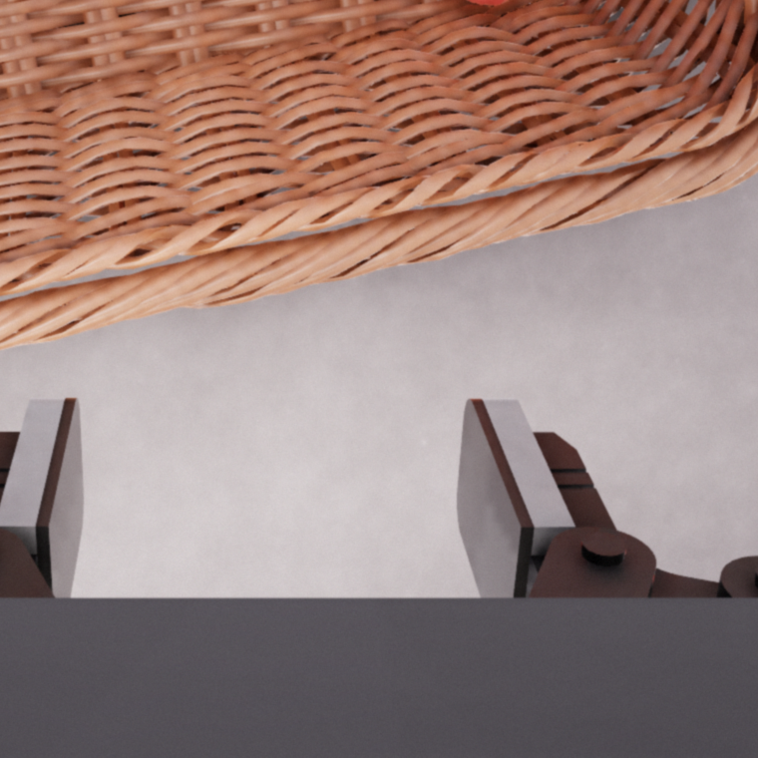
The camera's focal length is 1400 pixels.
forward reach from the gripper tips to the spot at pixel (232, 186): 81 millimeters
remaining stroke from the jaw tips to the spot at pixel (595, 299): 139 millimeters
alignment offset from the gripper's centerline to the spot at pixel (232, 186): left 5 millimeters, up 15 millimeters
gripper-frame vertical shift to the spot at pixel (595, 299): down 34 millimeters
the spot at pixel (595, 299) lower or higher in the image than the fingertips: higher
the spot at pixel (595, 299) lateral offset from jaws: right 86 millimeters
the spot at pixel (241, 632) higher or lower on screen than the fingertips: lower
